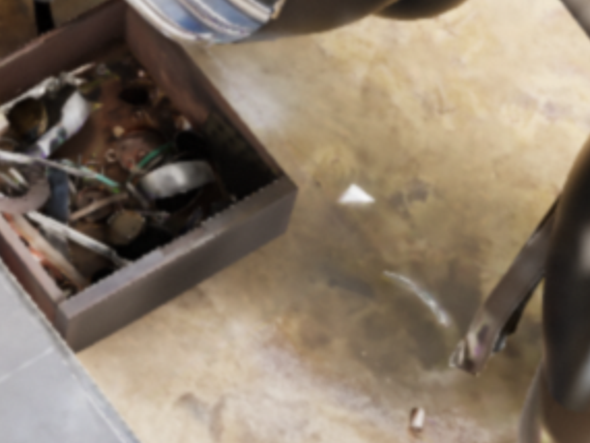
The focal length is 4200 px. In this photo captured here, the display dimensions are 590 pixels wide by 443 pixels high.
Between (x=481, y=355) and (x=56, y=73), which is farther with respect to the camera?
(x=56, y=73)

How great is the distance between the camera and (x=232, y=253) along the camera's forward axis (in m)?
4.510

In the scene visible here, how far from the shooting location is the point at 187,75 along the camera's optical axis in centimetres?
454.7

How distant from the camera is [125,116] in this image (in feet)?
15.059

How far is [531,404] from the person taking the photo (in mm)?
4229

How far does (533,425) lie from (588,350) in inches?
7.20

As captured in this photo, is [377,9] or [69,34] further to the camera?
[69,34]

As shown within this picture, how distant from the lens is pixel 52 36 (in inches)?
178.28

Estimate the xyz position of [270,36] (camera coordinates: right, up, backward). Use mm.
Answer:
(-25, 185, -4199)

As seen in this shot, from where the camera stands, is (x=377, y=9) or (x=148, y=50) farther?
(x=148, y=50)

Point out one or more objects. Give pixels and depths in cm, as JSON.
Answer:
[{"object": "curved metal band", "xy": [177, 172], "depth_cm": 451.3}, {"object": "steel clutch plate", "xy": [36, 193], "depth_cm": 450.7}]

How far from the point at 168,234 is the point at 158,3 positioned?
27.2 centimetres

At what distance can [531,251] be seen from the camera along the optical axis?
13.708 feet

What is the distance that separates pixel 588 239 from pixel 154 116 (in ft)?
2.240

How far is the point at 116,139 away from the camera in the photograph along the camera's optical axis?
4575 mm

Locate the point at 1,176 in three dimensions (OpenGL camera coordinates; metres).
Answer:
(-0.316, 0.048, -4.516)

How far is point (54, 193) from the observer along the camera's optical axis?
177.84 inches

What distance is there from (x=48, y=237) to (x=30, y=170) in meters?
0.081
